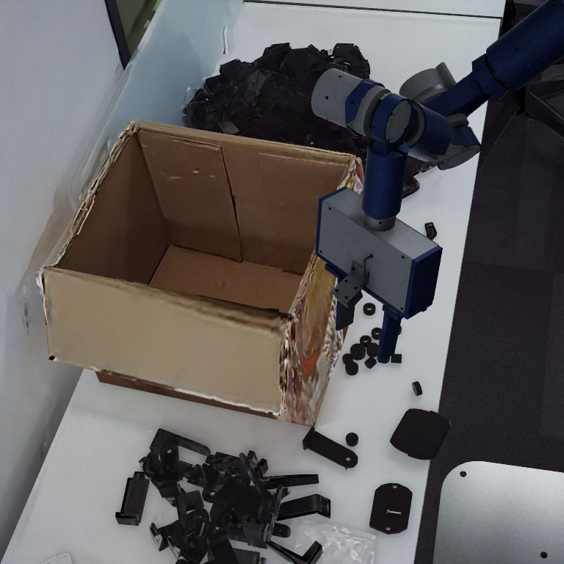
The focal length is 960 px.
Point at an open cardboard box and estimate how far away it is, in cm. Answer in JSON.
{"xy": [221, 224], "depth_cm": 167.1}
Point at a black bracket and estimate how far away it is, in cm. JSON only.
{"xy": [185, 501], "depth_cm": 144.1}
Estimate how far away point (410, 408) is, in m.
1.507
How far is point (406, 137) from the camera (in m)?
1.103
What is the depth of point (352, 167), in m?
1.452
